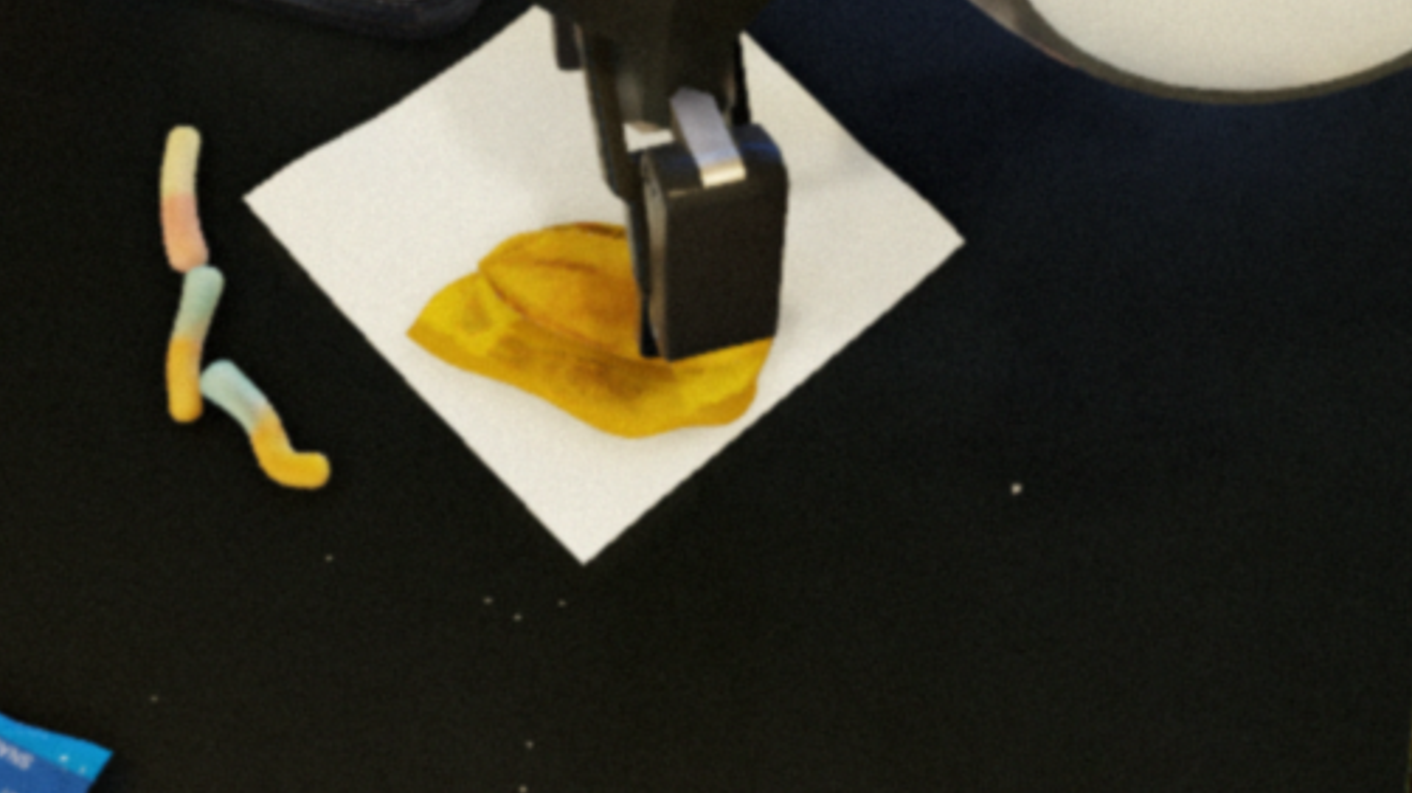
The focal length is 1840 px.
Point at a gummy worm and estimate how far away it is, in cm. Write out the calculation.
Location: (260, 423)
Endpoints: (204, 371), (315, 486)
Size in the image = √((315 − 204)² + (486 − 371)²) = 160 px
Actual size ≈ 5.0 cm
Distance = focal length × actual size / size in the image = 1840 × 5.0 / 160 = 57.5 cm
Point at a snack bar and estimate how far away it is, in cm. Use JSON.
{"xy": [15, 771], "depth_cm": 49.1}
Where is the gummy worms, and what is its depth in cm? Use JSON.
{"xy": [181, 206], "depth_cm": 57.7}
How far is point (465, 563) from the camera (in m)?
0.54
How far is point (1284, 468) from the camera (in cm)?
58.7
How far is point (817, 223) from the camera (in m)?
0.60
